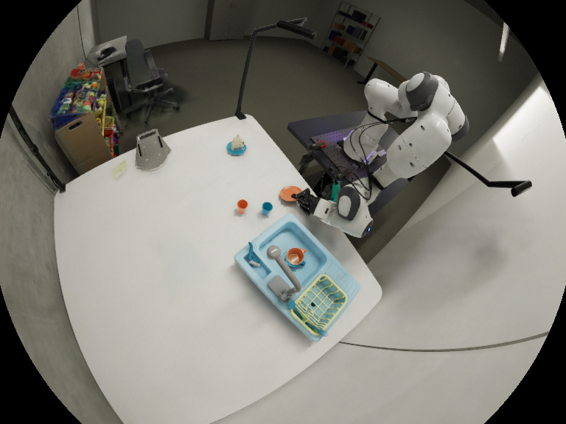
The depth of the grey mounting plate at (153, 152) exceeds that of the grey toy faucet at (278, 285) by 19.9 cm.
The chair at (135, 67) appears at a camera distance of 116.3 cm.
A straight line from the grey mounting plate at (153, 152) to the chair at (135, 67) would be 135.9 cm long.
